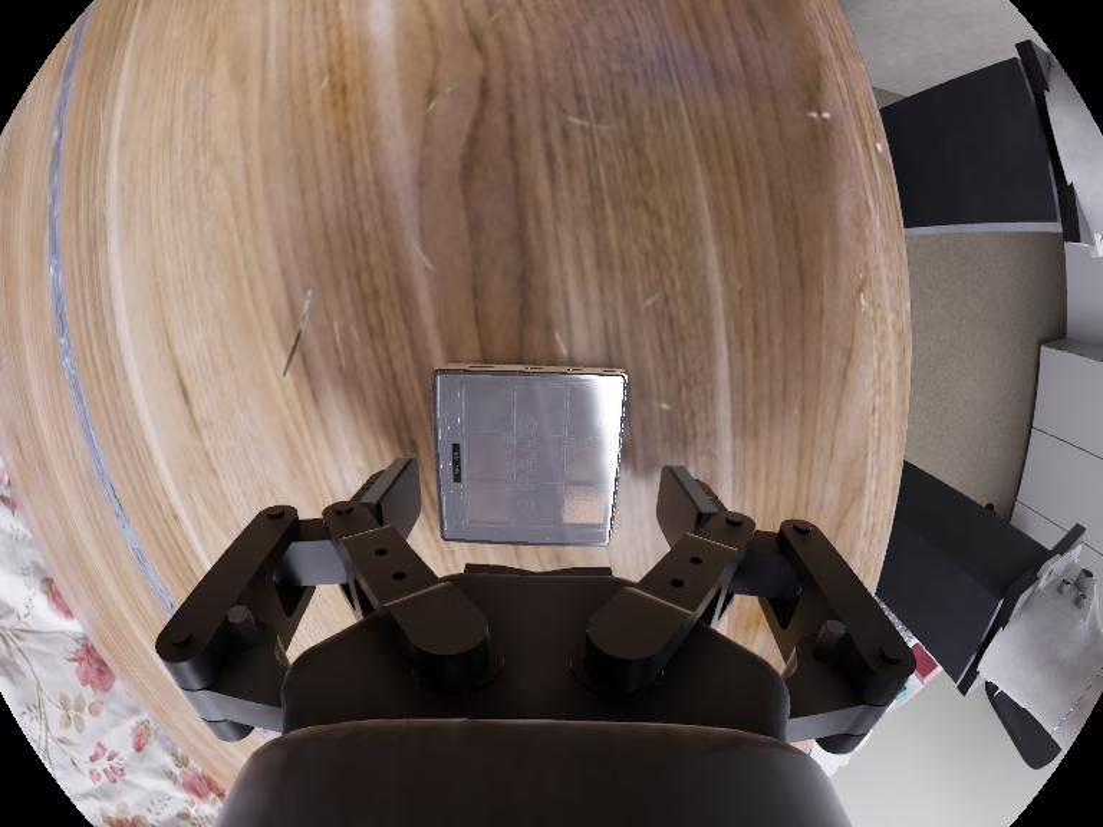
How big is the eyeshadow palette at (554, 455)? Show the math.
Physical span ≈ 6.7 cm
Edge pixels: (433, 452), (620, 457)
Span in the image = √((620 - 433)² + (457 - 452)²) = 187 px
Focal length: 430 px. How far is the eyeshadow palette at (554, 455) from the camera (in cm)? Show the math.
Distance from the camera = focal length × physical span / span in the image = 430 × 6.7 / 187 = 15.4 cm
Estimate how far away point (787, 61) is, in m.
0.118
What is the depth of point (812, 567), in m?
0.079
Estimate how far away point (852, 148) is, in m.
0.129
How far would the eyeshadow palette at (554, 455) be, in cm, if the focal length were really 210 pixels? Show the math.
Distance from the camera = focal length × physical span / span in the image = 210 × 6.7 / 187 = 7.5 cm
